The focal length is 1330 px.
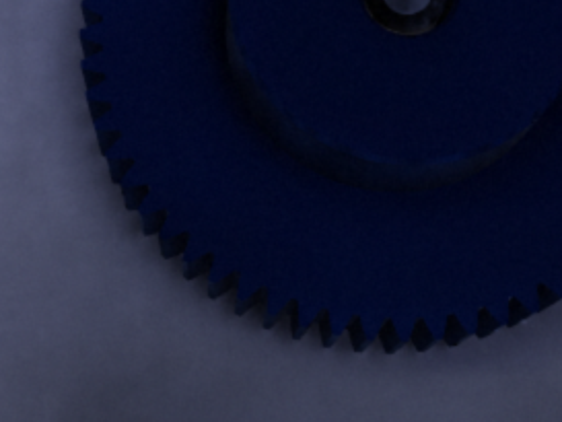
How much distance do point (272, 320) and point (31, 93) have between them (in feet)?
0.119

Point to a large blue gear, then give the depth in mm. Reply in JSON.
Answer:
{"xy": [404, 190], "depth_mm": 130}

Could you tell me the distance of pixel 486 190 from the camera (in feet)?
0.430

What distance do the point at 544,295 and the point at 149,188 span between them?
0.131ft

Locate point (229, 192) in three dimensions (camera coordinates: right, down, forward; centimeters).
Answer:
(-0.5, -0.2, 13.0)

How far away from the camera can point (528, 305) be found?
0.423 ft

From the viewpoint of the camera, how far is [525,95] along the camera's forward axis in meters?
0.122

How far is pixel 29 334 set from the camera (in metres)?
0.135

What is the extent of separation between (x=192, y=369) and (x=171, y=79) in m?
0.030

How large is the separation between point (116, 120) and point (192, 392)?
2.9cm

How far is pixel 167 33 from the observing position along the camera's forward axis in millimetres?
133

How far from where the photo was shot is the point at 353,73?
0.122 meters

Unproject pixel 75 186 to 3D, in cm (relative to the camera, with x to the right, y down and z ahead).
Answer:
(-2.2, -0.3, 13.9)

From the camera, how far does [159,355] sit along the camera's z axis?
0.445ft

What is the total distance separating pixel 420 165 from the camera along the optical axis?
0.121 metres
